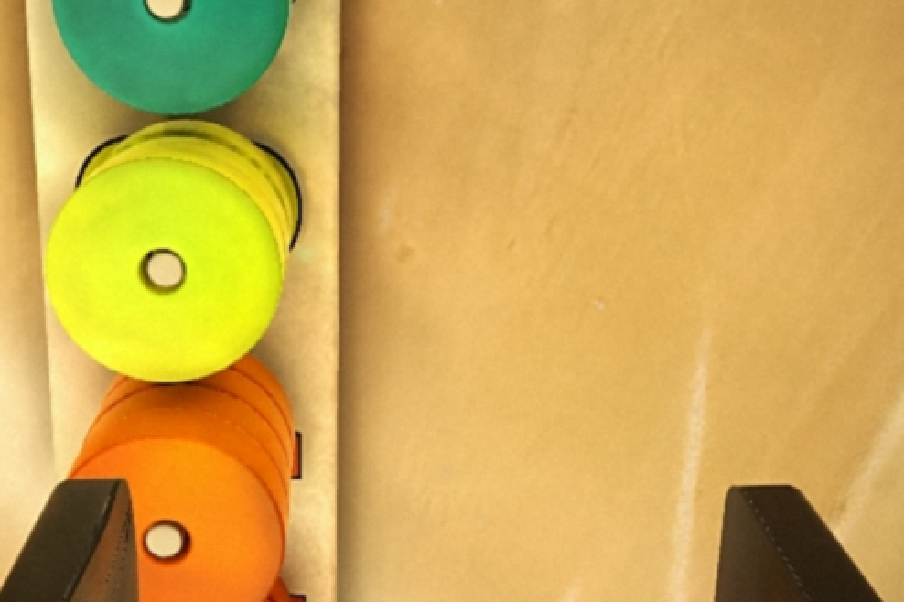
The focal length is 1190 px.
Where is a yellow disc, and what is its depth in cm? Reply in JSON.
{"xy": [216, 306], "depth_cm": 18.6}
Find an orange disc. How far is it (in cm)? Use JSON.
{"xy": [154, 399], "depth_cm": 19.5}
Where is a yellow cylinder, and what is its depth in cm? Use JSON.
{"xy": [235, 139], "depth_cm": 20.4}
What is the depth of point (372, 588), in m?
0.248
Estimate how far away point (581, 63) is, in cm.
22.0
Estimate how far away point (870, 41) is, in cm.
22.0
